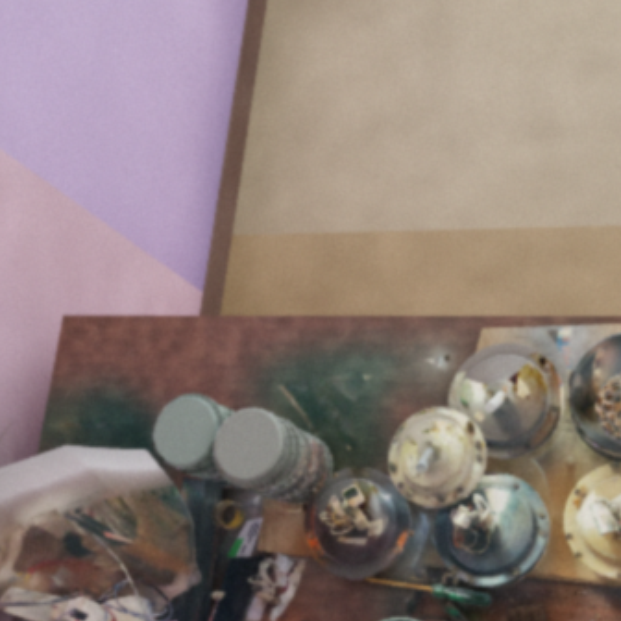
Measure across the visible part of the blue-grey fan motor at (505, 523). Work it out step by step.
Physical size: about 18.3 cm
Opposite edges: (447, 569), (541, 497)
Size in pixels = sqrt((541 - 447)^2 + (569 - 497)^2) = 118 px
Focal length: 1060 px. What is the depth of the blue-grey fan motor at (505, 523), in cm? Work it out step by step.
Distance from the camera = focal length * physical size / size in pixels = 1060 * 18.3 / 118 = 164.4 cm
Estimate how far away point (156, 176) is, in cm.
255.5
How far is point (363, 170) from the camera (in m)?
2.842
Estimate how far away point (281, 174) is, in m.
2.919
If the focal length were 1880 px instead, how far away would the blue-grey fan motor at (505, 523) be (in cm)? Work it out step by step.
Distance from the camera = focal length * physical size / size in pixels = 1880 * 18.3 / 118 = 291.6 cm
